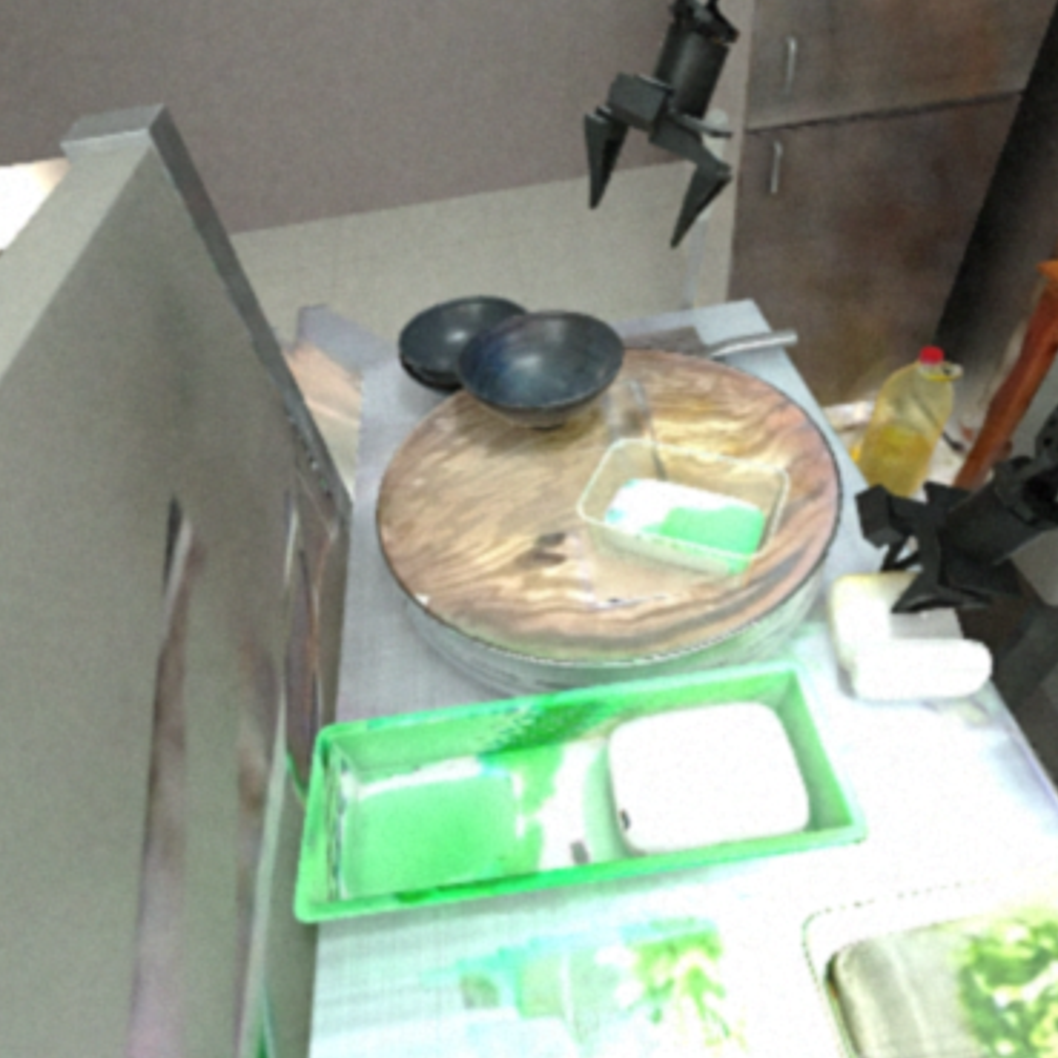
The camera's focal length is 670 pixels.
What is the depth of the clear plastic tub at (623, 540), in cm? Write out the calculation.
Physical size ≈ 16.9 cm
Edges: (588, 486), (774, 533)
Size in the image = √((774 - 588)² + (533 - 486)²) = 192 px
Distance from the camera = focal length × physical size / size in the image = 670 × 16.9 / 192 = 59.0 cm
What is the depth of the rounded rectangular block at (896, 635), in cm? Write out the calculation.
Physical size ≈ 11.4 cm
Edges: (832, 635), (963, 635)
Size in the image = 963 - 832 = 131 px
Distance from the camera = focal length × physical size / size in the image = 670 × 11.4 / 131 = 58.3 cm
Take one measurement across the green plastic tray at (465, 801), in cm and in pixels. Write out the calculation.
Physical size ≈ 41.9 cm
Edges: (304, 826), (839, 748)
Size in the image = √((839 - 304)² + (826 - 748)²) = 541 px
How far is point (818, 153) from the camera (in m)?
1.38
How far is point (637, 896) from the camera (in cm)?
52.2
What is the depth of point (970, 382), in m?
1.74
